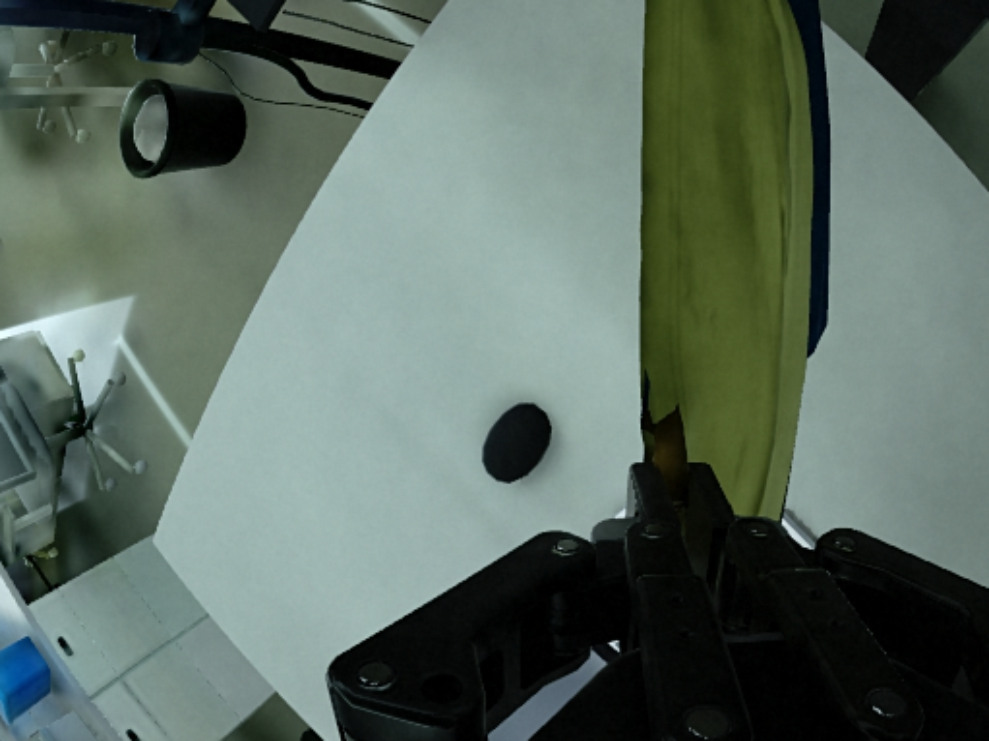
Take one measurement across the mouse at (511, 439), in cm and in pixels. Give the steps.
Physical size ≈ 5.7 cm
Edge pixels: (495, 422), (537, 465)
Size in the image = √((537 − 495)² + (465 − 422)²) = 60 px
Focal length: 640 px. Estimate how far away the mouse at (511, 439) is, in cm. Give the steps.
Distance = focal length × physical size ÷ size in the image = 640 × 5.7 ÷ 60 = 60.8 cm
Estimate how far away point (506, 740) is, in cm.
54.7
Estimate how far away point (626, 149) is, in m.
0.50
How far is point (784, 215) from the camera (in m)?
0.23
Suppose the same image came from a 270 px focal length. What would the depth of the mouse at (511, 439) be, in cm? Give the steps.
Distance = focal length × physical size ÷ size in the image = 270 × 5.7 ÷ 60 = 25.6 cm
